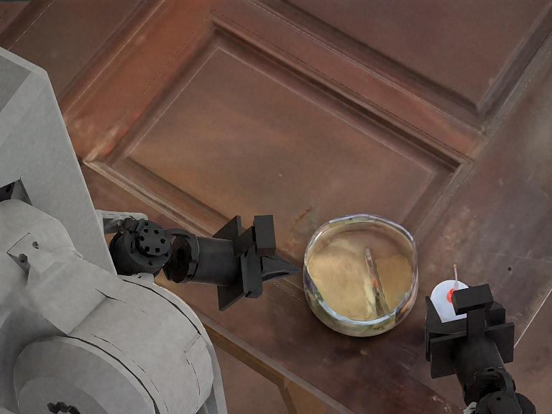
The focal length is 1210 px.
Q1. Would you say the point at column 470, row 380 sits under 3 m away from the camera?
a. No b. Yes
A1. b

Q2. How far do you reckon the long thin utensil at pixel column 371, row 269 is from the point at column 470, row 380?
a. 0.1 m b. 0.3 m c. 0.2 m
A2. b

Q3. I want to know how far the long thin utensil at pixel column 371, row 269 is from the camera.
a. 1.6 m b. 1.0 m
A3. a

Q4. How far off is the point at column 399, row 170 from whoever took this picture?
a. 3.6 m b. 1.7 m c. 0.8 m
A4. b

